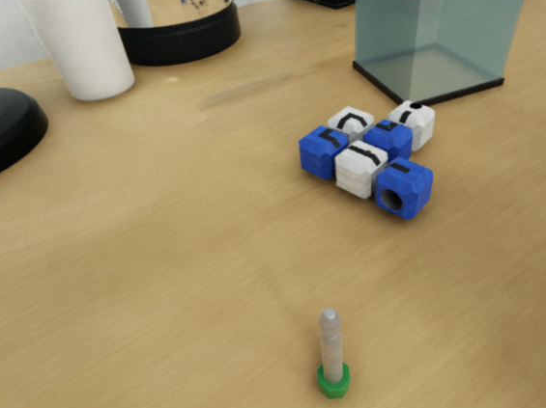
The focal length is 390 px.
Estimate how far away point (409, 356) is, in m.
0.179
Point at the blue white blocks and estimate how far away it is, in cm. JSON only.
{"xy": [378, 156], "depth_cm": 24.7}
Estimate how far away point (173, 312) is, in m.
0.204
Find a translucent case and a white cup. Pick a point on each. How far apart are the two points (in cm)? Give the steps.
Translucent case: pixel (436, 32), depth ≈ 29.9 cm
White cup: pixel (83, 41), depth ≈ 34.6 cm
Gap in the image plane ≈ 29.9 cm
Depth gap = 34.6 − 29.9 = 4.7 cm
Total distance = √(gap in the image plane² + depth gap²) = √(29.9² + 4.7²) = 30.3 cm
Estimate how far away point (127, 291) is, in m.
0.215
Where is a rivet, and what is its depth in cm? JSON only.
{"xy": [333, 365], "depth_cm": 15.1}
